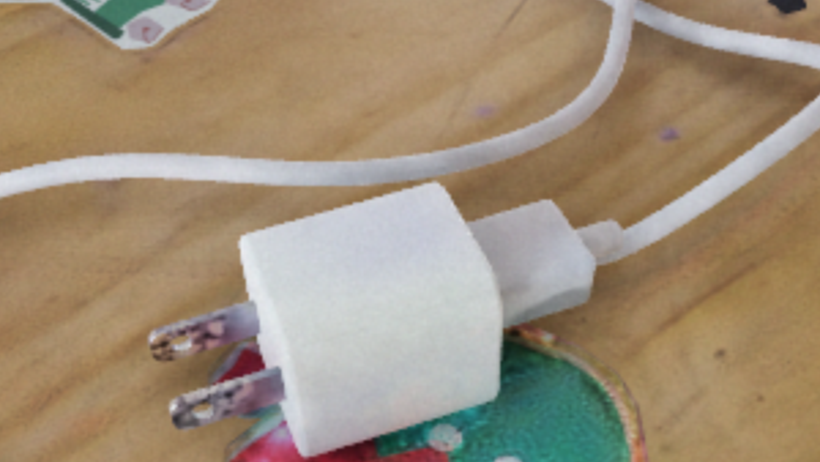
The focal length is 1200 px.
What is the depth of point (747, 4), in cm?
22.8
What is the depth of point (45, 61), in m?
0.237
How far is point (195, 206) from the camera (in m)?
0.206
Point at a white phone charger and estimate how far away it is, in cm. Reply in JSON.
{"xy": [427, 329], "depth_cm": 15.3}
